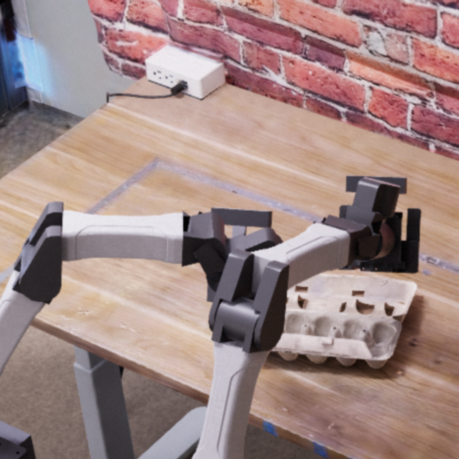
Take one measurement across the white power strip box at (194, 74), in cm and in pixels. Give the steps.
Real size ~ 15.2 cm
Edge pixels: (147, 58), (221, 84)
Size in pixels = sqrt((221 - 147)**2 + (84 - 58)**2) = 78 px
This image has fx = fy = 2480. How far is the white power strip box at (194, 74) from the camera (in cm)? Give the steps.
Depth = focal length * real size / size in pixels = 2480 * 15.2 / 78 = 483.3 cm
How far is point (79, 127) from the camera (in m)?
4.649
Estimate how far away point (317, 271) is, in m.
3.617
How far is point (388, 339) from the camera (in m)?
3.991
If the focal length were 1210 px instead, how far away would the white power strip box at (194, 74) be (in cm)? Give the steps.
Depth = focal length * real size / size in pixels = 1210 * 15.2 / 78 = 235.8 cm
